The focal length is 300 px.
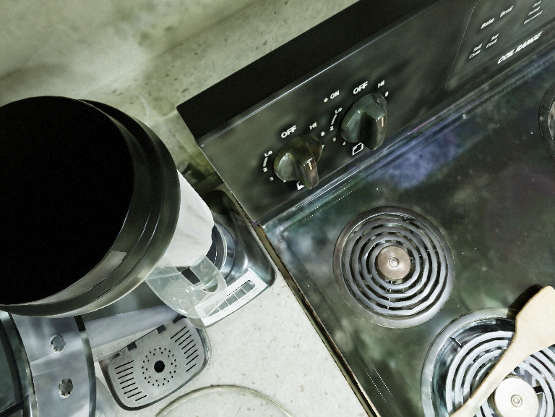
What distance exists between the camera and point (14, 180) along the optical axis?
6.67 inches

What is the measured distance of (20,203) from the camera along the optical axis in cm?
16.6

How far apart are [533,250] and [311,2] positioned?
1.579 feet

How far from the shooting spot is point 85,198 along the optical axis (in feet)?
0.54

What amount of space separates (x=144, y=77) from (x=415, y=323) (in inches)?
18.36

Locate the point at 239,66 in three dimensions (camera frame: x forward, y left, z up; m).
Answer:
(0.323, 0.040, 0.153)

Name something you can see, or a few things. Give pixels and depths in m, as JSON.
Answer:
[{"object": "coffee maker drip tray", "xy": [140, 369], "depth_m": 0.480}, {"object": "blender", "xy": [61, 189], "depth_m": 0.167}, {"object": "flat wooden spatula", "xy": [548, 316], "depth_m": 0.410}, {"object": "stove knob", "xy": [373, 116], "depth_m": 0.249}]

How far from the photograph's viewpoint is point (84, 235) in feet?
0.53

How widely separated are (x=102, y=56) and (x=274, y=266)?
38.1 centimetres

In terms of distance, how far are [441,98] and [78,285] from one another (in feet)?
1.27

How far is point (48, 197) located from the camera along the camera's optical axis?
16.6 centimetres

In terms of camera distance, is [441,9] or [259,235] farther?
[259,235]

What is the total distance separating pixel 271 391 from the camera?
1.556 ft

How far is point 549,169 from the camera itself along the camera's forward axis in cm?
47.3

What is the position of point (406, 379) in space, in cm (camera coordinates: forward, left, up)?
(42.3, -18.9, -24.9)

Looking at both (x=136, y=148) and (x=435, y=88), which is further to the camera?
(x=435, y=88)

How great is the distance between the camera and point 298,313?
0.50 metres

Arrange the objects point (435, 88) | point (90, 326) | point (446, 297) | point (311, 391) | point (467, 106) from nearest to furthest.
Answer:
point (90, 326) < point (435, 88) < point (446, 297) < point (311, 391) < point (467, 106)
